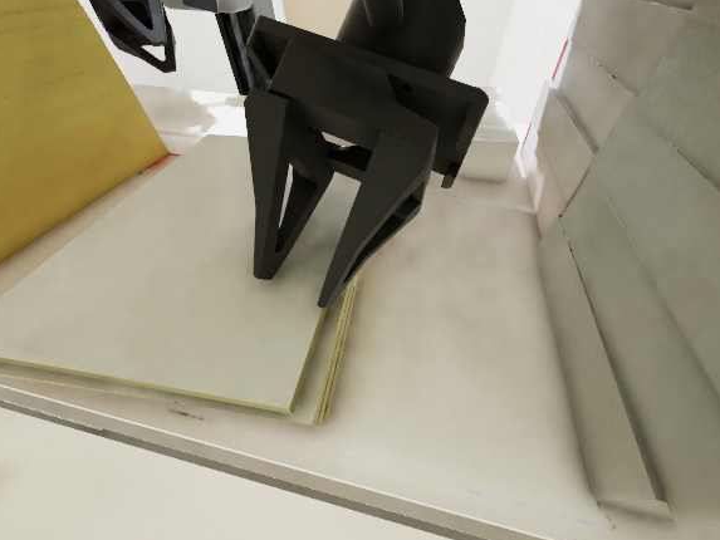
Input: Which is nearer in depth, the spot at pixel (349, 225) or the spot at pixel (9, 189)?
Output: The spot at pixel (349, 225) is in front.
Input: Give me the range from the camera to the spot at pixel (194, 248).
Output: Close to 6.6in.
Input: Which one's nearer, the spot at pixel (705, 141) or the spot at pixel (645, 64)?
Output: That's the spot at pixel (705, 141).
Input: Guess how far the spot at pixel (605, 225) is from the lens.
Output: 5.3in from the camera.
